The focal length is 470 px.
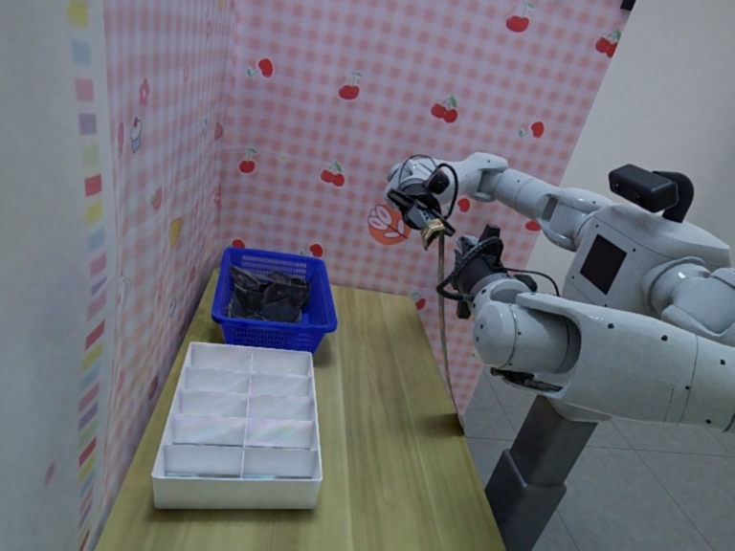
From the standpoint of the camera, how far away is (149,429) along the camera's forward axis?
31.80 inches

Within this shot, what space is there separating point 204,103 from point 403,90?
1.780 feet

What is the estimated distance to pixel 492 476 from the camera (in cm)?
116.3

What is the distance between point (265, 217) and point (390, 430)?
0.688 m

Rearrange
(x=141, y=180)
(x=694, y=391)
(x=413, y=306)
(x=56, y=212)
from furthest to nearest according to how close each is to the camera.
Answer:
(x=413, y=306) > (x=141, y=180) > (x=694, y=391) > (x=56, y=212)

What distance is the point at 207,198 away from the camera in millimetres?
1113

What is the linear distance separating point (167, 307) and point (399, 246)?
72.6 cm

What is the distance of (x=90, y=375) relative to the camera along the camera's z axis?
0.496 metres

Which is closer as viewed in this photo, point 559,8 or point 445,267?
point 559,8

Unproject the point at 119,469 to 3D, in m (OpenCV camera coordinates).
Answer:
(-0.397, 0.310, 0.751)

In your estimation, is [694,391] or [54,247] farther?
[694,391]

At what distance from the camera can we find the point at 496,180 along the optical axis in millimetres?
1180

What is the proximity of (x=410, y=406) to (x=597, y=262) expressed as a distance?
0.476 m

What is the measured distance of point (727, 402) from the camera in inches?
16.59

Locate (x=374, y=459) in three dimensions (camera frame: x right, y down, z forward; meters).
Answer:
(0.013, 0.338, 0.861)

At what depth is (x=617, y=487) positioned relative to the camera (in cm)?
198.4

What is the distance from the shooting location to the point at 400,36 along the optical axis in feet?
3.811
